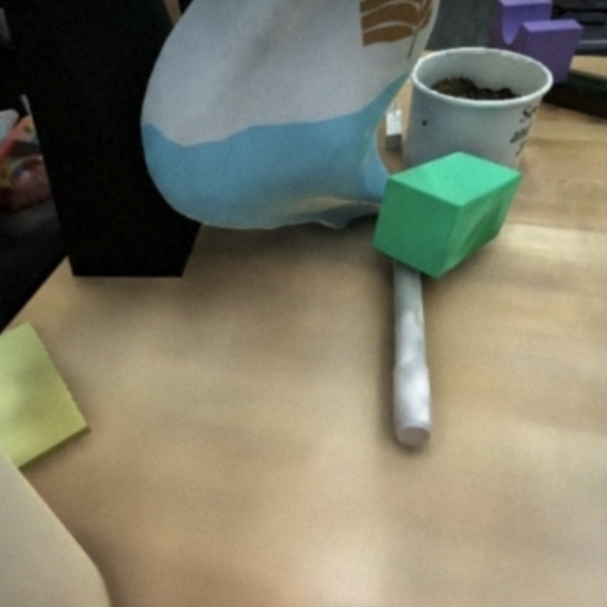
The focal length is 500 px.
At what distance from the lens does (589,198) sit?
301mm

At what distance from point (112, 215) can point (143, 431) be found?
10.6cm

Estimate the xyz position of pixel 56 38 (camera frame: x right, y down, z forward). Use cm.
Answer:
(-9.2, -9.8, 18.1)

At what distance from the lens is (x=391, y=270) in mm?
265

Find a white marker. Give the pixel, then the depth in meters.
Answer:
[412,380], 0.196 meters

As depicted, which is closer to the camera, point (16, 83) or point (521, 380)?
point (521, 380)

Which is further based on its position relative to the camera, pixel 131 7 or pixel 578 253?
pixel 578 253

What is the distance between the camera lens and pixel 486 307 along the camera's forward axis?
24.4cm

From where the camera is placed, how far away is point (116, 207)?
235mm

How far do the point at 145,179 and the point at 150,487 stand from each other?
14.0 centimetres

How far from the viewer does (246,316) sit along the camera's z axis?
0.245 m

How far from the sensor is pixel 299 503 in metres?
0.181

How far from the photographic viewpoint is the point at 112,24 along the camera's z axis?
0.720 feet

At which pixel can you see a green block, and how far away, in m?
(441, 232), 0.219 m

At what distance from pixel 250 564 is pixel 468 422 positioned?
99mm

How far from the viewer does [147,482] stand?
0.188 metres

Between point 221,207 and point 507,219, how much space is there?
0.568ft

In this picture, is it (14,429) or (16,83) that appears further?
(16,83)

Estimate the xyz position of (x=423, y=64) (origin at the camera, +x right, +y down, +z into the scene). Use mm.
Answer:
(77, -153, 319)

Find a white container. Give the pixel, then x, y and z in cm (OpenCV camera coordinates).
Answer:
[504,136], at (11.6, -9.7, 29.0)
